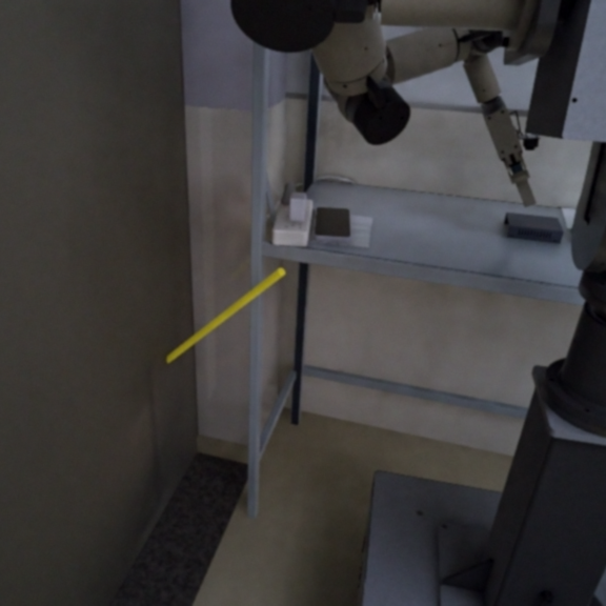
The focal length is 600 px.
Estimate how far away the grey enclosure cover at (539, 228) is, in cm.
106.7
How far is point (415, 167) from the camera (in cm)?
133.8
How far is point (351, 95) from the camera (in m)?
0.848
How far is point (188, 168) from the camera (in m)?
1.315
